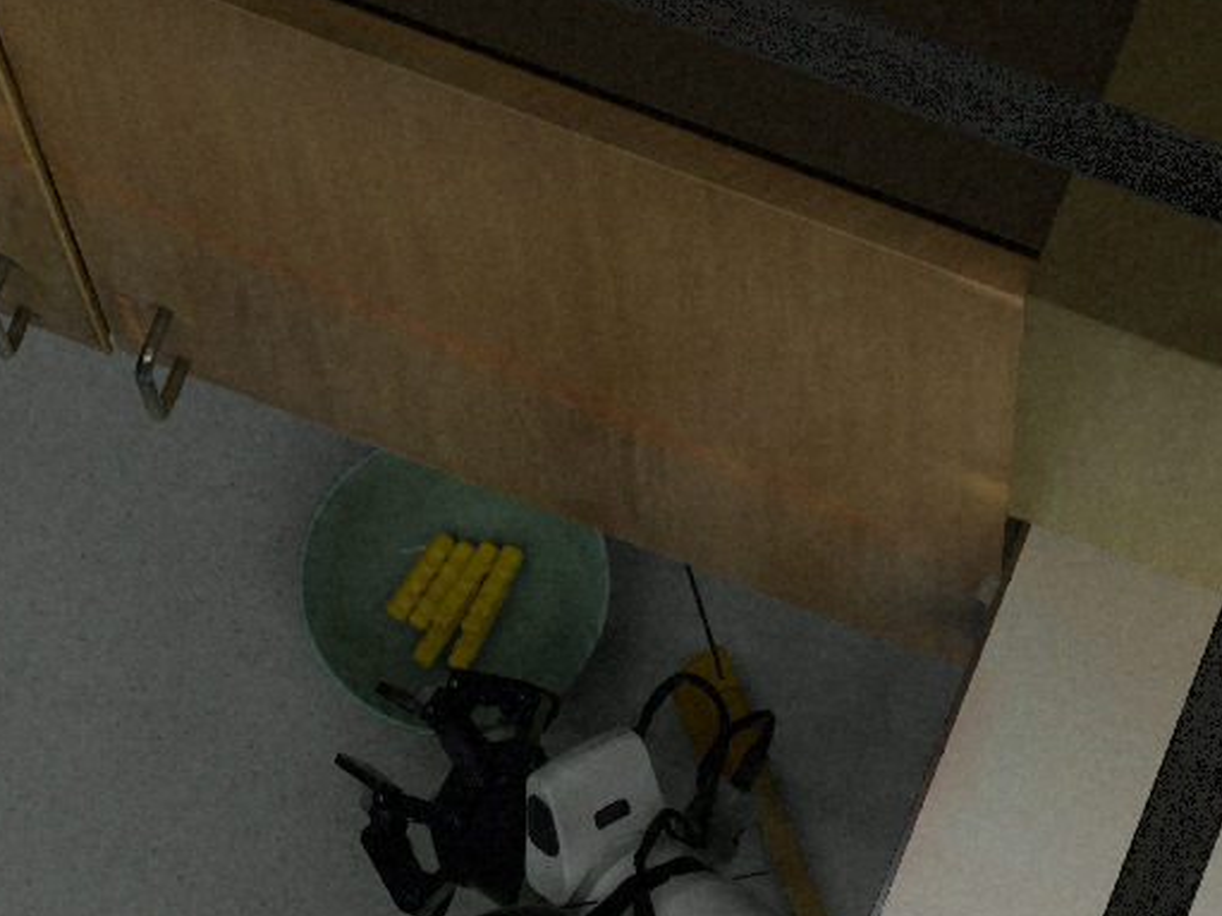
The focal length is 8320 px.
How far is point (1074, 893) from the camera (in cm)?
355.7
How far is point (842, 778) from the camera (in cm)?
444.5
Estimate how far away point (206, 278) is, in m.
3.762
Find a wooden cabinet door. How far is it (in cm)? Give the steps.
Position in the image: (192, 135)
Opposite edges: (36, 133), (1009, 493)
Size in the image = √((1009 − 36)² + (493 − 133)²) = 1037 px
Actual size ≈ 44.9 cm
Distance = focal length × actual size / size in the image = 8320 × 44.9 / 1037 = 360.2 cm
